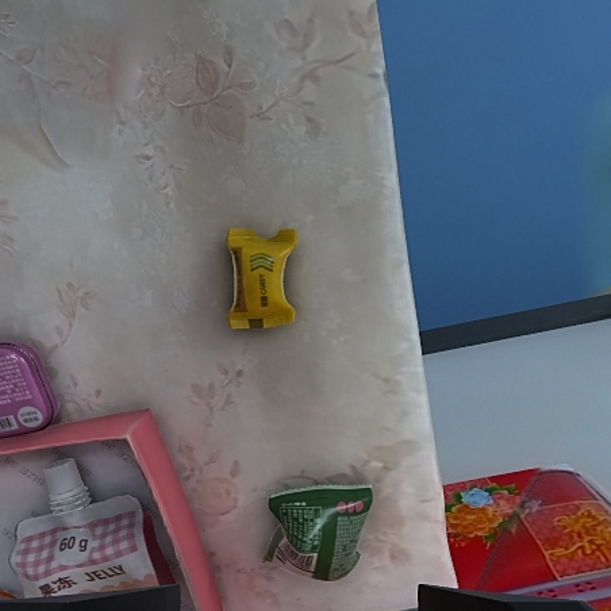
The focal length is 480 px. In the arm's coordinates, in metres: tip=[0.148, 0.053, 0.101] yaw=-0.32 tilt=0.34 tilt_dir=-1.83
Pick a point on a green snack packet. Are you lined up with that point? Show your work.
Green snack packet: pixel (330, 545)
Spot straight below the gripper: (301, 454)
Gap right in the image: about 0.015 m
Gap up in the image: about -0.039 m
Image right, in the arm's axes = (cos(yaw), sin(yaw)) = (cos(-0.32), sin(-0.32)) = (0.949, -0.315)
Image up, in the arm's axes = (-sin(yaw), cos(yaw)) = (0.315, 0.949)
Move = gap right * image right + gap up * image up = 0.015 * (0.949, -0.315) + (-0.039) * (0.315, 0.949) = (0.002, -0.042) m
New position = tip + move = (0.148, 0.053) + (0.002, -0.042) = (0.150, 0.011) m
Distance to move = sqrt(0.002^2 + (-0.042)^2) = 0.042 m
Lined up (within 0.02 m)? 0.042 >= 0.02, so no
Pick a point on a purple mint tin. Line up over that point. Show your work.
Purple mint tin: pixel (2, 396)
Spot straight below the gripper: (301, 454)
Gap right in the image: about -0.148 m
Gap up in the image: about 0.043 m
Image right, in the arm's axes = (cos(yaw), sin(yaw)) = (cos(-0.32), sin(-0.32)) = (0.949, -0.315)
Image up, in the arm's axes = (-sin(yaw), cos(yaw)) = (0.315, 0.949)
Move = gap right * image right + gap up * image up = -0.148 * (0.949, -0.315) + 0.043 * (0.315, 0.949) = (-0.127, 0.087) m
New position = tip + move = (0.148, 0.053) + (-0.127, 0.087) = (0.021, 0.140) m
Distance to move = sqrt((-0.127)^2 + 0.087^2) = 0.154 m
Lined up already (within 0.02 m)? 0.154 >= 0.02, so no
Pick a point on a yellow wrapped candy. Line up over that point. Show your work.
Yellow wrapped candy: pixel (272, 308)
Spot straight below the gripper: (301, 454)
Gap right in the image: about -0.012 m
Gap up in the image: about 0.085 m
Image right, in the arm's axes = (cos(yaw), sin(yaw)) = (cos(-0.32), sin(-0.32)) = (0.949, -0.315)
Image up, in the arm's axes = (-sin(yaw), cos(yaw)) = (0.315, 0.949)
Move = gap right * image right + gap up * image up = -0.012 * (0.949, -0.315) + 0.085 * (0.315, 0.949) = (0.015, 0.084) m
New position = tip + move = (0.148, 0.053) + (0.015, 0.084) = (0.163, 0.137) m
Distance to move = sqrt(0.015^2 + 0.084^2) = 0.085 m
Lined up already (within 0.02 m)? 0.085 >= 0.02, so no
